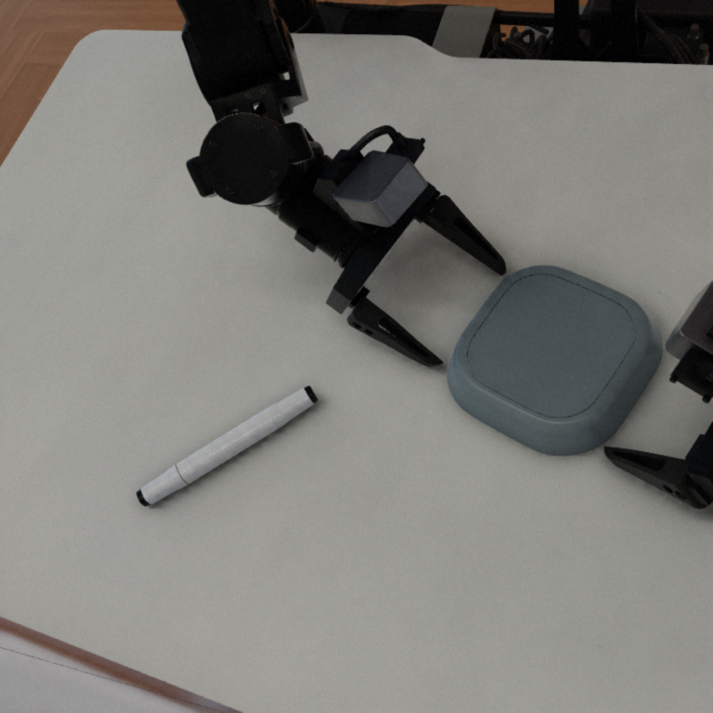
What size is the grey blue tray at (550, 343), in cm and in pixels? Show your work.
Physical span ≈ 12.4 cm
Edges: (477, 312), (634, 406)
Apparent span = √((634 − 477)² + (406 − 312)²) = 183 px
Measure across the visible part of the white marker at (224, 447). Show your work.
Physical span ≈ 7.9 cm
Edges: (179, 476), (272, 418)
Apparent span = √((272 − 179)² + (476 − 418)²) = 110 px
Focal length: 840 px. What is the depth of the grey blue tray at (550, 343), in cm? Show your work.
Depth = focal length × physical span ÷ apparent span = 840 × 12.4 ÷ 183 = 56.9 cm
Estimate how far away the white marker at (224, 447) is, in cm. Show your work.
Depth = focal length × physical span ÷ apparent span = 840 × 7.9 ÷ 110 = 60.3 cm
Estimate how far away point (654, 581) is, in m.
0.503
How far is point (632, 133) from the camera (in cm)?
66.5
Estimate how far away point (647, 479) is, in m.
0.511
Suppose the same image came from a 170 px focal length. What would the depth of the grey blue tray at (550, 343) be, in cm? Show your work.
Depth = focal length × physical span ÷ apparent span = 170 × 12.4 ÷ 183 = 11.5 cm
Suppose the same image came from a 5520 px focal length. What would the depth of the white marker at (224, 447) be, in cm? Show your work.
Depth = focal length × physical span ÷ apparent span = 5520 × 7.9 ÷ 110 = 396.4 cm
